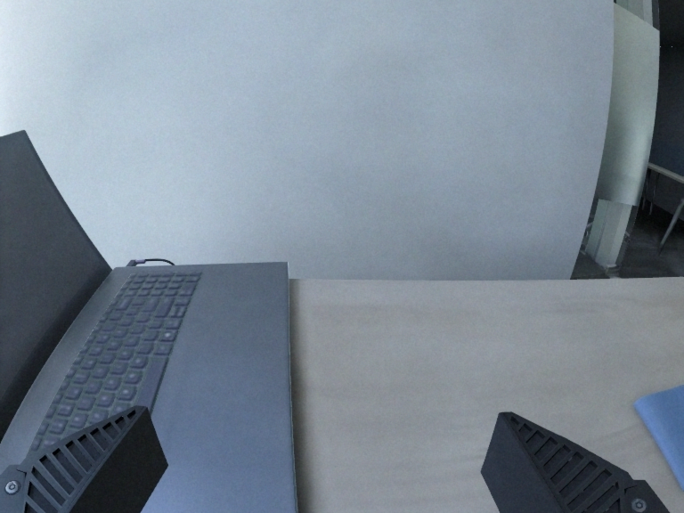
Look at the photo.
Would you say point (297, 454) is behind point (92, 324), depth-wise, from the camera's view? Yes or no?
No

Would you say point (467, 295) is behind point (25, 399), depth-wise, from the camera's view? Yes or no?
Yes

Could you estimate how far point (196, 419) is from the camera in cm?
21.4

What is the distance between the camera and point (653, 379) in cm?
23.8

Please determine how far apart point (196, 419) and point (297, 454) are. Measure in cm.
7.8

camera to point (681, 368) distance pls
Measure in cm.
24.1

How far apart, point to point, are point (681, 368) and point (653, 379) in cm?
6.8

